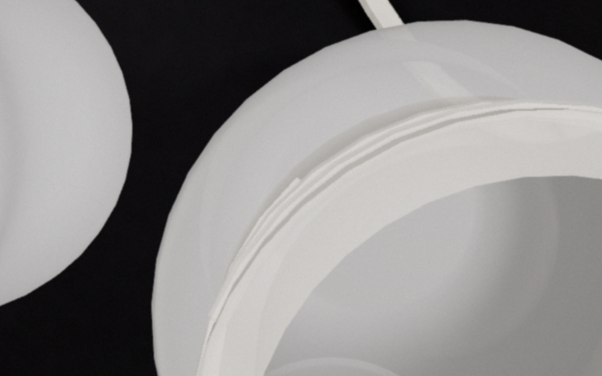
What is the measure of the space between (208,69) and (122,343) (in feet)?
0.161

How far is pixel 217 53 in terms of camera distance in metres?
0.140

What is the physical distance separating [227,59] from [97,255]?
40 millimetres

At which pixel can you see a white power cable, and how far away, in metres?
(382, 13), 0.134 metres

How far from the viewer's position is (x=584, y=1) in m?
0.139

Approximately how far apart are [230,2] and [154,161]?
0.029m

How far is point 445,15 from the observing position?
14.0cm

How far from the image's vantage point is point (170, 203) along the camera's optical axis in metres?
0.143

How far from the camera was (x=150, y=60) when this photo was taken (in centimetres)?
14.0

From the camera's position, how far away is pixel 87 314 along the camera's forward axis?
145mm

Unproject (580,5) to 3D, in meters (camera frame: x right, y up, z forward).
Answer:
(0.046, 0.030, 0.139)

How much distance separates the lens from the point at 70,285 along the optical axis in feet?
0.474

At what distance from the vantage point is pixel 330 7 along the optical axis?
0.139 meters

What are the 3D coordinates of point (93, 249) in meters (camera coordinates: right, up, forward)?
(-0.035, -0.010, 0.144)

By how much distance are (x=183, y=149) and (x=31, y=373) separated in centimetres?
4.7
